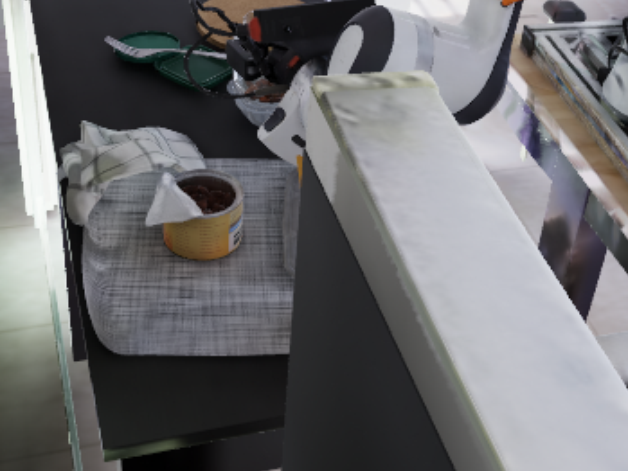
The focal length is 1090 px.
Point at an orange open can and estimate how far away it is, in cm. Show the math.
Pixel: (216, 229)
Edge pixels: (148, 214), (242, 214)
Apparent size = 242 − 148 = 94 px
Physical size ≈ 9.8 cm
Distance from the camera = focal length × physical size ÷ apparent size = 1090 × 9.8 ÷ 94 = 113.6 cm
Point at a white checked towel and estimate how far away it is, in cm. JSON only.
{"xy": [112, 162], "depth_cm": 117.4}
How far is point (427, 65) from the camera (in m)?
1.065
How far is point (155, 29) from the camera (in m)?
1.553
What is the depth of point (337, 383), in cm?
63.5
